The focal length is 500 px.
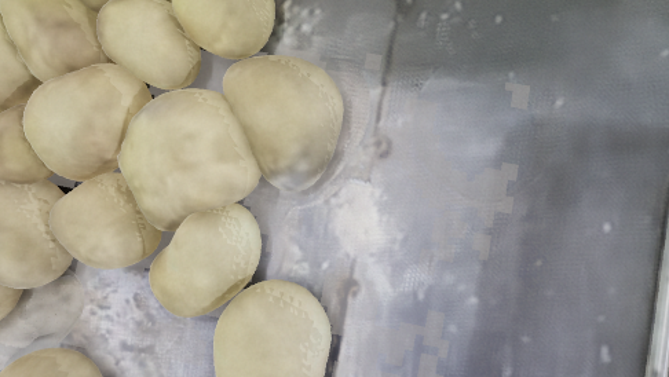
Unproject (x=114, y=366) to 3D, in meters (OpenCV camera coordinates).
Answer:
(-0.128, 0.103, 0.326)

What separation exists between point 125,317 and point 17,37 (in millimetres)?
174

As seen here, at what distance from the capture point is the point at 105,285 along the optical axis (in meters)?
0.33

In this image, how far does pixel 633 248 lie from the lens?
27.2 cm

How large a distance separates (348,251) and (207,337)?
0.10 m

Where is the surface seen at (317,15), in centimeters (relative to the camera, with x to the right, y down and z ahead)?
(-1.0, -11.1, 30.4)

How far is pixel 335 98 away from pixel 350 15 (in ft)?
0.20

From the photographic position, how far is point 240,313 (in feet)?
0.88

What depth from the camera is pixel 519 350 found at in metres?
0.28

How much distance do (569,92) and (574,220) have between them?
0.07 m

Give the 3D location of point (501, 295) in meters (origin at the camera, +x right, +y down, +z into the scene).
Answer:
(0.097, 0.059, 0.286)

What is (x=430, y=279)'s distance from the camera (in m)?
0.29

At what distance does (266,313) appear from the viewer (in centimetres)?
26.5

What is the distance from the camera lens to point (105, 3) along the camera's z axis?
29.4 centimetres

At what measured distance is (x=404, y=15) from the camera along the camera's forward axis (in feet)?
0.97

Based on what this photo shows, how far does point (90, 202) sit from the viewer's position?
0.29m

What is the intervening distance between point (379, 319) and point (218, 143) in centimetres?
13.6
